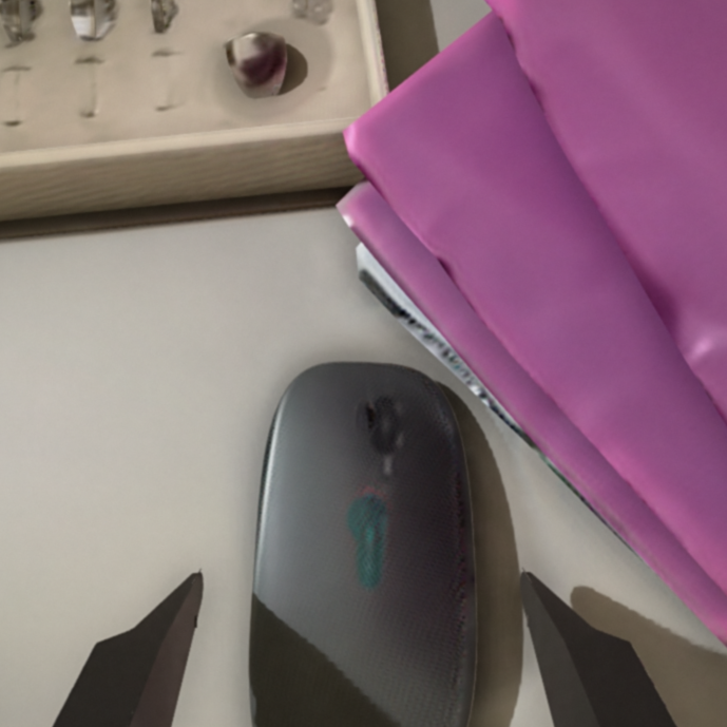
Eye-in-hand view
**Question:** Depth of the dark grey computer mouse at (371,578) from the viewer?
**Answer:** ~0.157 metres

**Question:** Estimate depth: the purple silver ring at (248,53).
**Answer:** ~0.184 metres

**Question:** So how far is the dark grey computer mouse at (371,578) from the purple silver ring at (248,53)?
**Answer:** ~0.145 metres

